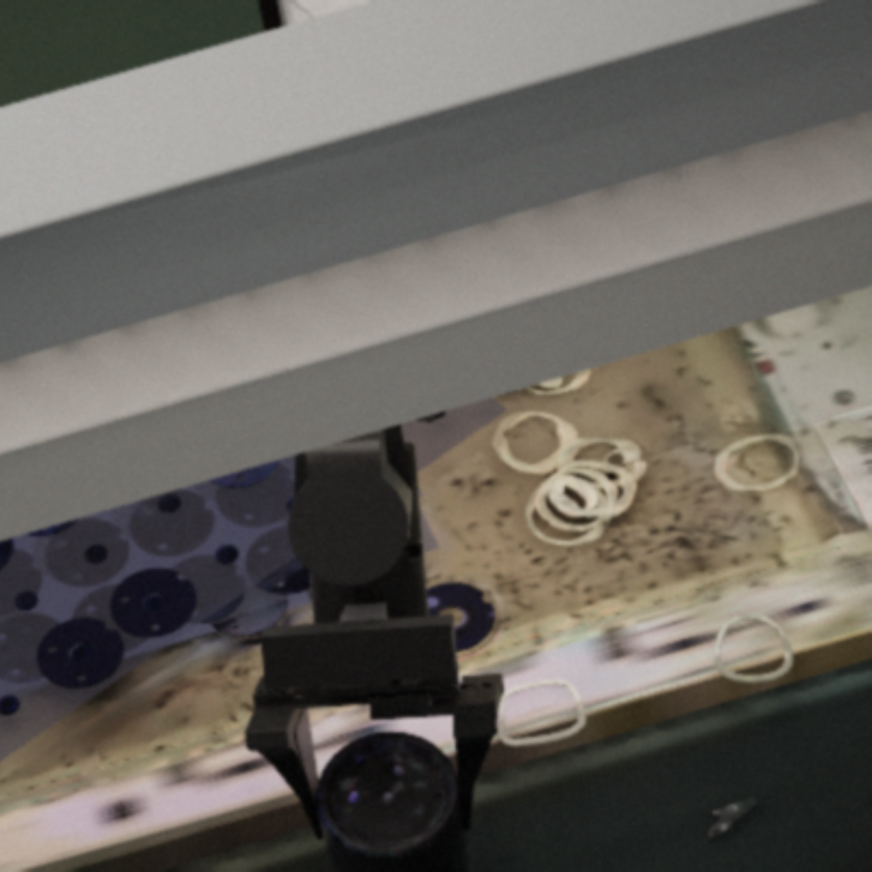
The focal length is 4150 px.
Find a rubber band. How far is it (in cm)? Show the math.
Pixel: (718, 461)
Edge pixels: (715, 463), (800, 463)
Size in pixels = 800 - 715 = 85 px
True size ≈ 4.7 cm
Depth = focal length · true size / size in pixels = 4150 · 4.7 / 85 = 229.5 cm
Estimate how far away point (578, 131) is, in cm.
91.1
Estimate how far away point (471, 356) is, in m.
0.917
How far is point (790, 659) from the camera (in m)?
2.216
